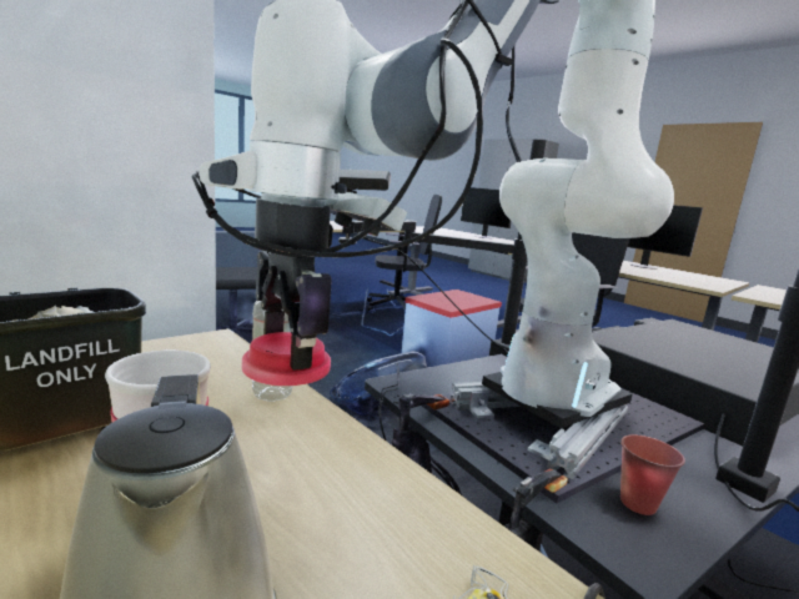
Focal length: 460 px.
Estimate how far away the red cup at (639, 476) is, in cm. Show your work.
Real span ≈ 10.1 cm
Endpoints: (625, 506), (658, 440)
Span in the image = √((658 − 625)² + (506 − 440)²) = 74 px
Depth = focal length × real span / span in the image = 460 × 10.1 / 74 = 62.8 cm
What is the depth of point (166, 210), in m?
0.982
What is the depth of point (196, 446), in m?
0.272
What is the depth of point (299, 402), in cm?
72.8
